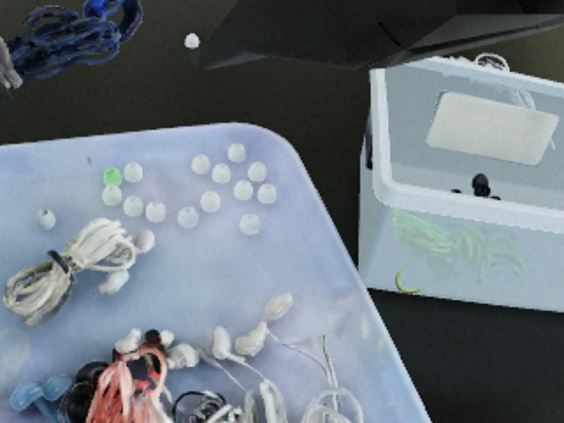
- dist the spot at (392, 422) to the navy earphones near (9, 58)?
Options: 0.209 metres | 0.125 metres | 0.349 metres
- 0.209 metres
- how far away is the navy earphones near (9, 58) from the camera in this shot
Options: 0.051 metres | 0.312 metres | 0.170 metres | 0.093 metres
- 0.170 metres
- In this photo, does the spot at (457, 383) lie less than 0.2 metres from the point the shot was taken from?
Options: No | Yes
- No
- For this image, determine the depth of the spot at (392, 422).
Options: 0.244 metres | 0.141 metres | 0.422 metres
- 0.244 metres
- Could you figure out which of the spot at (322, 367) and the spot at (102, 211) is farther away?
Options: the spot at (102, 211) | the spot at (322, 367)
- the spot at (102, 211)
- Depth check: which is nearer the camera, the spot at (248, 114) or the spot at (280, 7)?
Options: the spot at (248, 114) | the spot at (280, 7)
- the spot at (280, 7)
